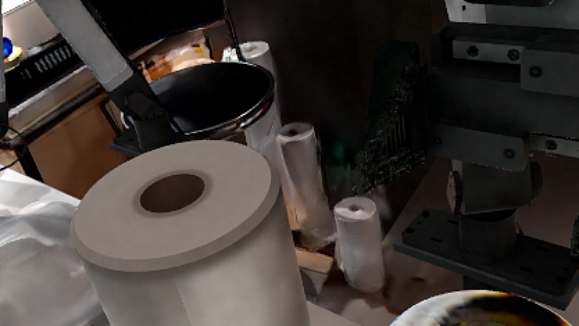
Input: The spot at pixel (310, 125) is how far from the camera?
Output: 195 centimetres
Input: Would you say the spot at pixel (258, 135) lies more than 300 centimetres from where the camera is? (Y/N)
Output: N
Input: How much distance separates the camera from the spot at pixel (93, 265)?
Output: 30 centimetres
